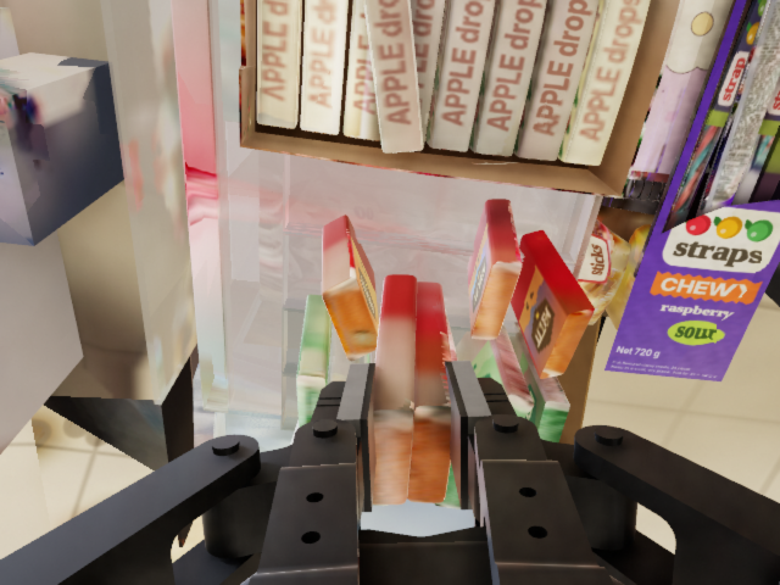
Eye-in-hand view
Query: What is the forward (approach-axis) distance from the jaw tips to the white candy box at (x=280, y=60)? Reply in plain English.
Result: 0.10 m along the approach axis.
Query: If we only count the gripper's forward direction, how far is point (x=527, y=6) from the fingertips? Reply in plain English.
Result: That'd be 0.09 m.
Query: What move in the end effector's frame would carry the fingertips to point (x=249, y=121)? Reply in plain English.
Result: The fingertips will meet point (x=249, y=121) after a gripper-frame move of 0.07 m left, 0.08 m up and 0.11 m forward.
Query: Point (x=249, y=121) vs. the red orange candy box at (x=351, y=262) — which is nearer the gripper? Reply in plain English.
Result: My pick is the red orange candy box at (x=351, y=262).
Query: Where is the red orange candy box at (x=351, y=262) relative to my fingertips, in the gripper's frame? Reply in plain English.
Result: Using the gripper's own axes, the move from the fingertips to the red orange candy box at (x=351, y=262) is 0.02 m left, 0.02 m up and 0.08 m forward.
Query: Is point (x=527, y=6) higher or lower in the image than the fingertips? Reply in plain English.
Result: In the image, point (x=527, y=6) appears higher than the fingertips.
